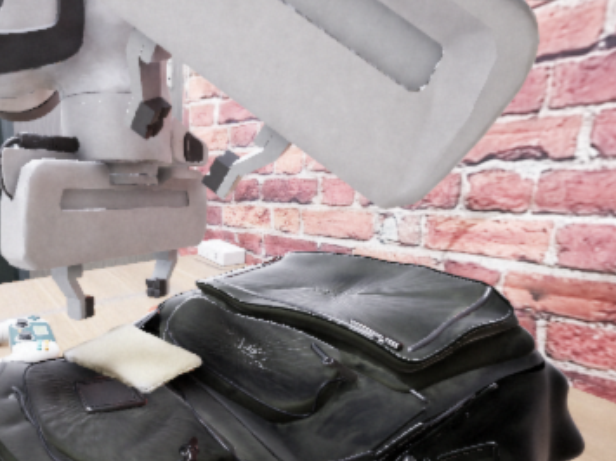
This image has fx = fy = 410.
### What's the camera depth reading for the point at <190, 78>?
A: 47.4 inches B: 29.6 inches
A

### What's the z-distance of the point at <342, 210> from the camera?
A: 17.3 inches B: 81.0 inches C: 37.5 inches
C

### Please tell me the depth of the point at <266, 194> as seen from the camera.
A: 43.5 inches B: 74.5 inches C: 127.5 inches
A

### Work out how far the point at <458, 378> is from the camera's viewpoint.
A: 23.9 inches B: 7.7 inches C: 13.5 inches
C

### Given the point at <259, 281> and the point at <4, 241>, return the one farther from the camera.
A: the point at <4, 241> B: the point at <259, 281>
B

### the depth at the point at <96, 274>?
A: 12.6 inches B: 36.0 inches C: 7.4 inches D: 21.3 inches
B

